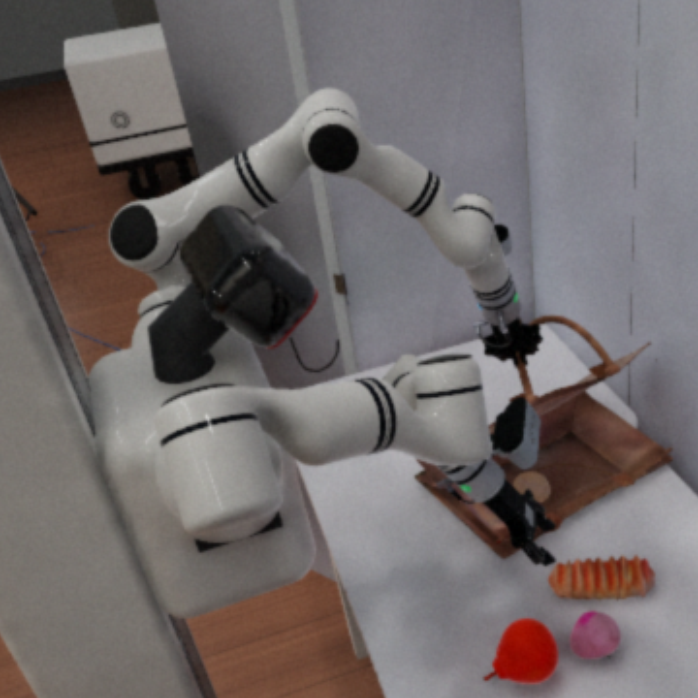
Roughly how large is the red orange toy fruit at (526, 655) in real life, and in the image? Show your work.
True size ~ 8.2 cm
Endpoints: (515, 682), (541, 622)
Size in pixels = sqrt((541 - 515)**2 + (682 - 622)**2) = 65 px
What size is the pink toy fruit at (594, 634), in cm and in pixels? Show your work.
True size ~ 6.5 cm
Endpoints: (570, 634), (620, 634)
Size in pixels = 620 - 570 = 50 px
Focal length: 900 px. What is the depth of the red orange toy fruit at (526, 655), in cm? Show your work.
Distance = focal length * true size / size in pixels = 900 * 8.2 / 65 = 113.5 cm
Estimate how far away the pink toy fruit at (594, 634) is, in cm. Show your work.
Distance = focal length * true size / size in pixels = 900 * 6.5 / 50 = 117.0 cm
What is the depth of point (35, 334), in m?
0.782
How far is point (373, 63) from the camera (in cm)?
157.4
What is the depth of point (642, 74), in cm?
131.9
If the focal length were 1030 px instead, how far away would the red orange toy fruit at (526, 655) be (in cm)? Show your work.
Distance = focal length * true size / size in pixels = 1030 * 8.2 / 65 = 129.9 cm
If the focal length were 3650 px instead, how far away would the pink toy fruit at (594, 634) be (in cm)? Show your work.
Distance = focal length * true size / size in pixels = 3650 * 6.5 / 50 = 474.5 cm
